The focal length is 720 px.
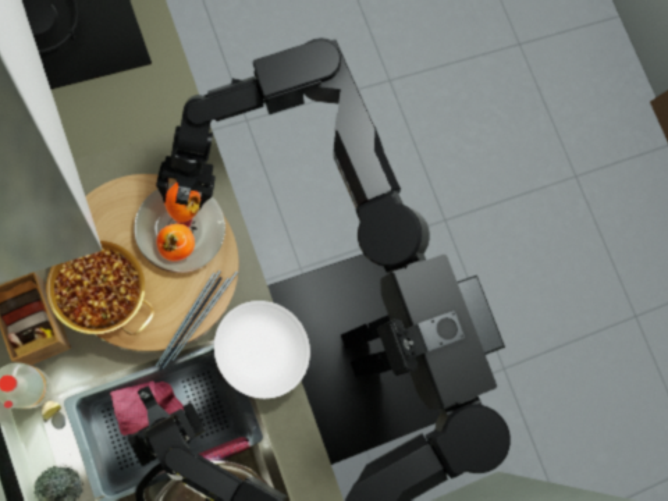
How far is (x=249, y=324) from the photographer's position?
5.459ft

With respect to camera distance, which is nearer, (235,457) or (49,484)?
(49,484)

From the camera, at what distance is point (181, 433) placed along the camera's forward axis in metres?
1.382

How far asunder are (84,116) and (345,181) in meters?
0.703

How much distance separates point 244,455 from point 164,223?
62.0cm

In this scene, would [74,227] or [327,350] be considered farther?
[327,350]

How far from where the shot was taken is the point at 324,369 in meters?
2.345

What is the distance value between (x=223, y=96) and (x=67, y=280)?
521 mm

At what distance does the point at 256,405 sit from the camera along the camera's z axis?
1.638 m

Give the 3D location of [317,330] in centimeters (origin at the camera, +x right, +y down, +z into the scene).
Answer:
(-5.3, 26.1, 236.6)

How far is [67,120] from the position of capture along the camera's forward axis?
1685 mm

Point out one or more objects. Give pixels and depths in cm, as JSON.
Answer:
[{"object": "brown box", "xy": [41, 352], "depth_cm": 145.9}, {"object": "orange persimmon", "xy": [178, 245], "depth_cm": 154.4}, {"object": "sink", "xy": [68, 448], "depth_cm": 153.9}, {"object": "vinegar bottle", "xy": [25, 394], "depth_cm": 140.5}, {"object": "grey steel wool scrubber", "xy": [59, 487], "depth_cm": 147.9}, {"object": "white bowl", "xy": [273, 352], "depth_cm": 166.5}]

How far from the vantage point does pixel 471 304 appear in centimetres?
146.4

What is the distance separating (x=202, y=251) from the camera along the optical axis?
1602 mm

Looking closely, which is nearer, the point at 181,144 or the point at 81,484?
the point at 181,144

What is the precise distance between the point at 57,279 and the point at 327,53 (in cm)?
73.5

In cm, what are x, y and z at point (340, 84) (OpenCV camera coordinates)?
(1.2, -32.2, 140.5)

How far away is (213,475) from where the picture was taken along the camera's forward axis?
1.322 m
